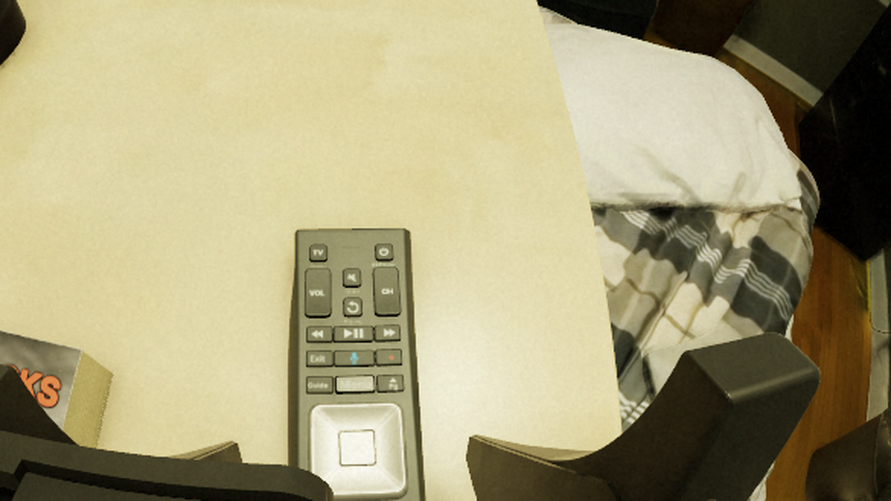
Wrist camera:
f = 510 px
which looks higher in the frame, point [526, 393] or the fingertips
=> Point [526, 393].
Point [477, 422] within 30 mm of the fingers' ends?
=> No.
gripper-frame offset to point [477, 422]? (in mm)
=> 51 mm to the right; 27 mm down; 34 mm forward.
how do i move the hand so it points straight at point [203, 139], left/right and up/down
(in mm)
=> 82 mm to the left; 60 mm up.
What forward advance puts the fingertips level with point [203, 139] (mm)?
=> 165 mm.
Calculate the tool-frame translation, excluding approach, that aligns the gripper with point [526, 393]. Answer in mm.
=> 74 mm to the right; 22 mm down.
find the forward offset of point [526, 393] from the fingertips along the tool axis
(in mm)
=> 43 mm.
